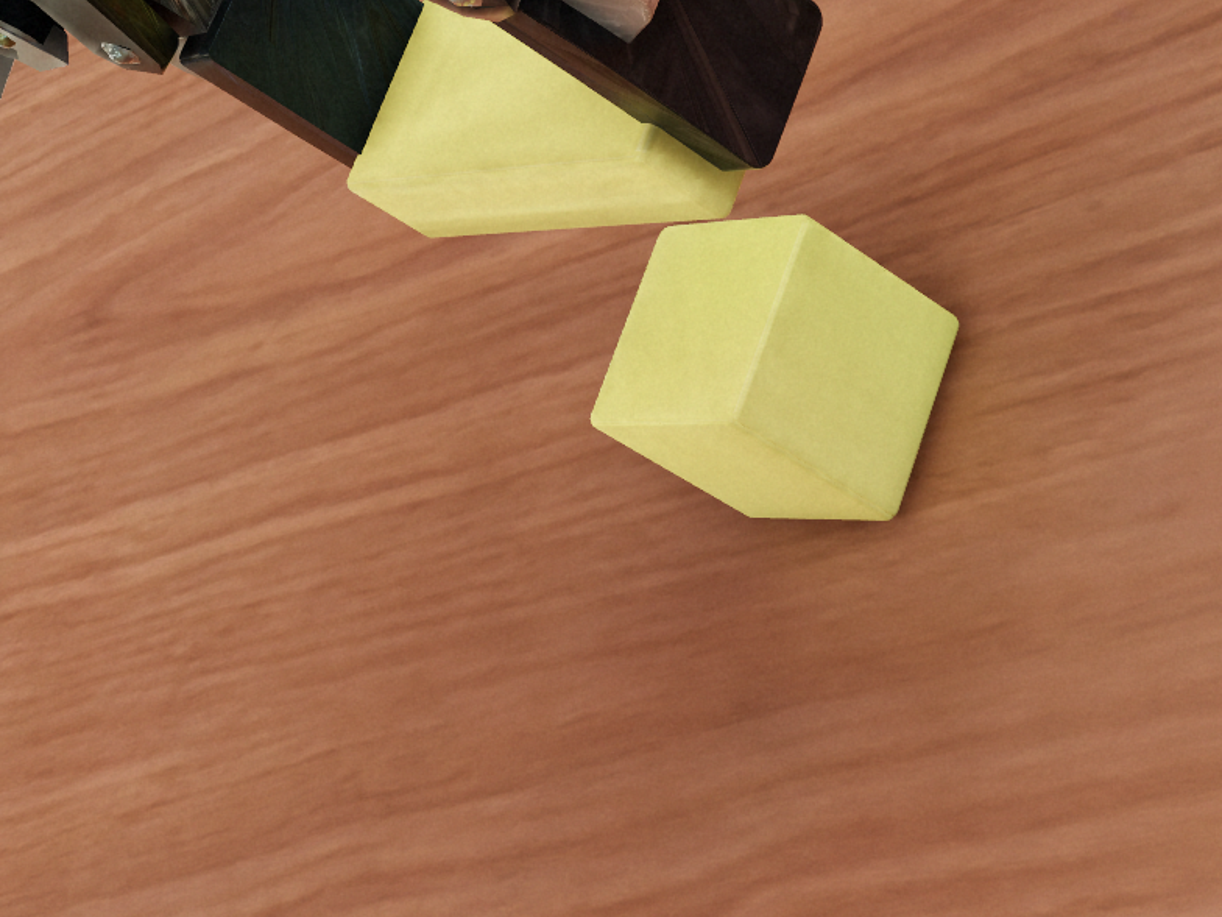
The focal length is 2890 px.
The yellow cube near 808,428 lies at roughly 35.4cm from the camera.
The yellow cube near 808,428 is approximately 4.0cm in width.
